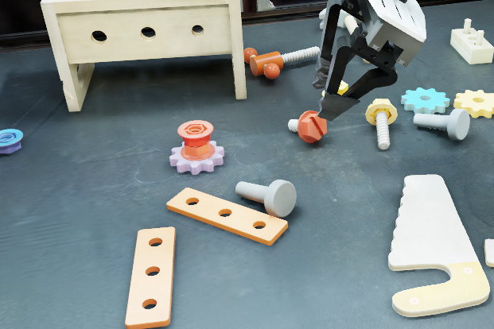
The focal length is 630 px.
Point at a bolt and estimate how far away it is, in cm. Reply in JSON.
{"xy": [306, 129], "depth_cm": 64.6}
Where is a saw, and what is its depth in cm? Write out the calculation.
Position in the image: (436, 242)
Edge pixels: (391, 248), (470, 240)
Size in the image = sqrt((470 - 391)**2 + (248 - 240)**2) = 79 px
Physical size ~ 6.6 cm
Distance from the camera = focal length * physical size / size in the image = 630 * 6.6 / 79 = 52.6 cm
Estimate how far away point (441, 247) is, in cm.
51.6
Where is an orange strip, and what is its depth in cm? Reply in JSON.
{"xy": [233, 223], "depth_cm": 54.5}
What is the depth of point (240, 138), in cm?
67.4
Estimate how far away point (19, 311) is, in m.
0.472
